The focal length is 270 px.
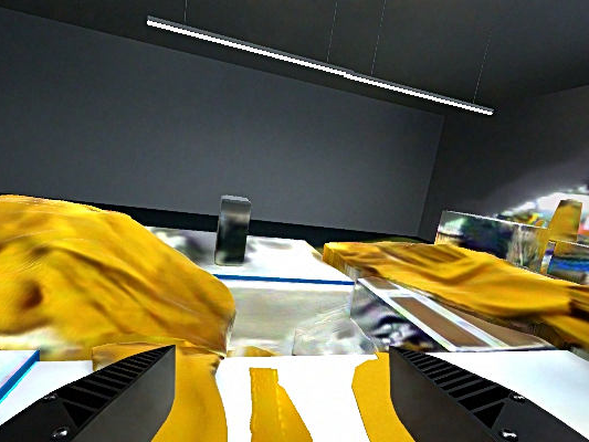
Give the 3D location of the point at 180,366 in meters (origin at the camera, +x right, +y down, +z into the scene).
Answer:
(-0.152, 0.194, 0.357)

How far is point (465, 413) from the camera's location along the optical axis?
0.08 m

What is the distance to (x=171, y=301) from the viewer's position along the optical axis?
0.57 metres

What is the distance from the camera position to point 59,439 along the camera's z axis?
6.2 cm

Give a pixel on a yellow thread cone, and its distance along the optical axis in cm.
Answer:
(568,224), 118.7 cm

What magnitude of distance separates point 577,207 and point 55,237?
1.76 metres

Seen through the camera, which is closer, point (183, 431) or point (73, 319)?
point (183, 431)

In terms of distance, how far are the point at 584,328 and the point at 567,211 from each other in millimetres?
770

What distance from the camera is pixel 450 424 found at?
0.09m

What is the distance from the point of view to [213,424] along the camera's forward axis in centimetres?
28.6

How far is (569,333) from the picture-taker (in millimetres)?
656

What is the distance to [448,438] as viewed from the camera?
8.6 cm

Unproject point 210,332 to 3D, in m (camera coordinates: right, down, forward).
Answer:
(-0.172, 0.227, 0.549)

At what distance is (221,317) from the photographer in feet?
2.02

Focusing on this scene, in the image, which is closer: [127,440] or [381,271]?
[127,440]

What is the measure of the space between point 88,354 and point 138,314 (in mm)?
92

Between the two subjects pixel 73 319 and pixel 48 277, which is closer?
pixel 73 319

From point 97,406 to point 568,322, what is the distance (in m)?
0.92
